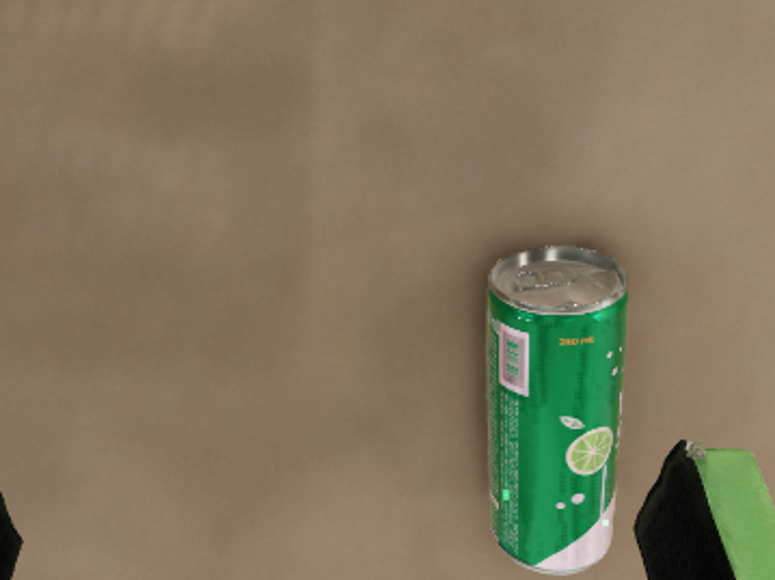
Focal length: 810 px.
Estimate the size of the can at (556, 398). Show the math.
Physical size ≈ 13.8 cm
Edges: (556, 245), (556, 575)
Size in pixels = 575 - 245 = 330 px
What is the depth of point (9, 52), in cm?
29.4
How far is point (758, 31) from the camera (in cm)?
29.0
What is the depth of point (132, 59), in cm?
29.5
